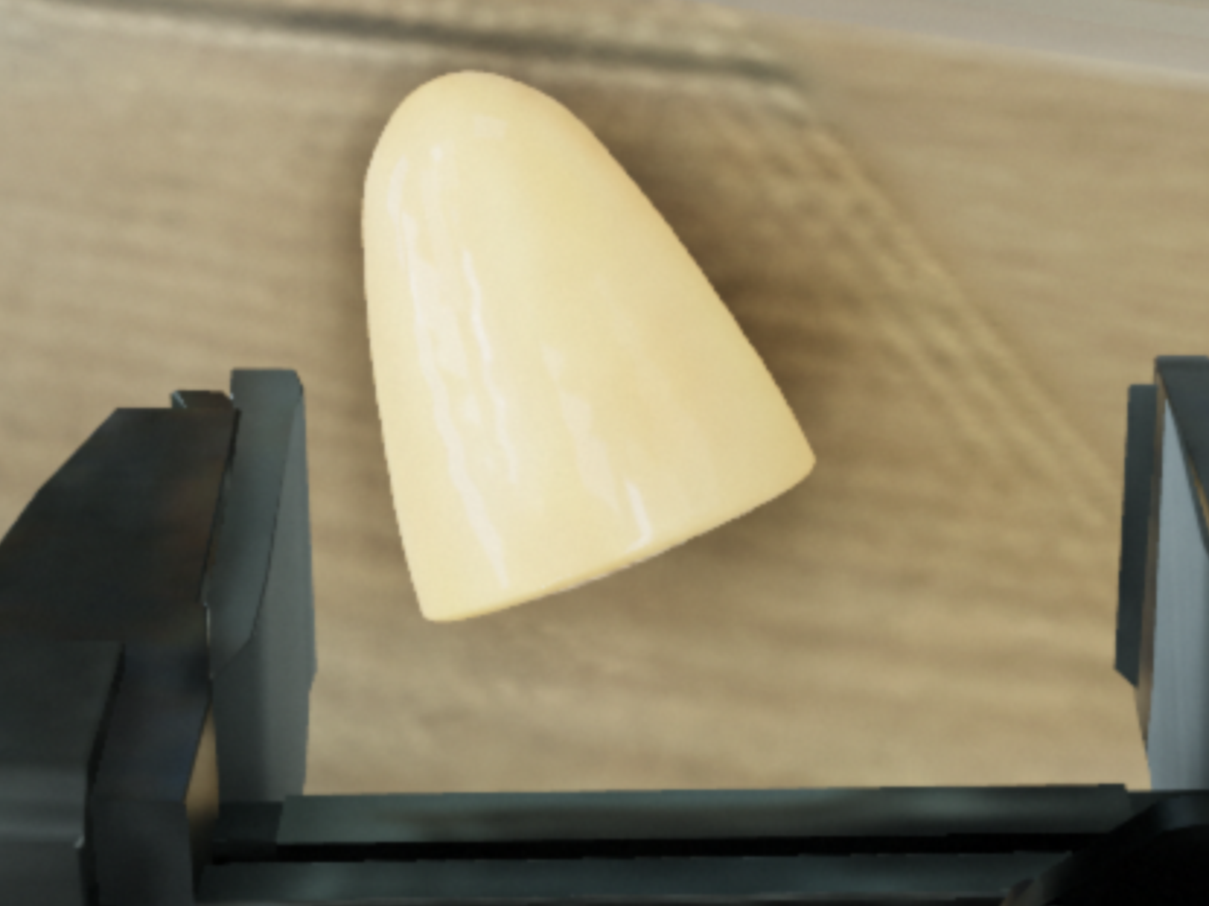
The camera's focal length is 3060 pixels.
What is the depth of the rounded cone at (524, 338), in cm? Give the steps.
True size ≈ 4.5 cm
Endpoints: (409, 96), (632, 564)
Size in pixels = √((632 - 409)² + (564 - 96)²) = 518 px
Distance from the camera = focal length × true size / size in pixels = 3060 × 4.5 / 518 = 26.6 cm
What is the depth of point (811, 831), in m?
0.16
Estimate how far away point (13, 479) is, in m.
0.29
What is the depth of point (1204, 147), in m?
0.28
